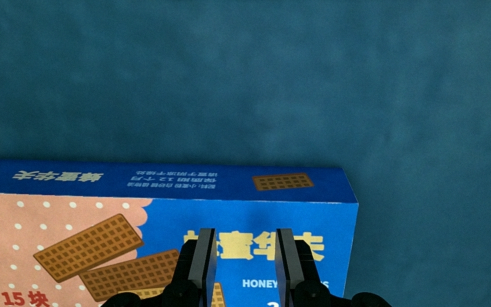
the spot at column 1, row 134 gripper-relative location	left by 14.8 cm; up by 3.1 cm; forward by 7.6 cm
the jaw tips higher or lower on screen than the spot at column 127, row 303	higher
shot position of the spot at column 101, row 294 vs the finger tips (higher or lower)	lower
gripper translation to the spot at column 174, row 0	left by 3.7 cm; up by 10.6 cm; forward by 6.8 cm
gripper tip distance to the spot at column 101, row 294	10.6 cm
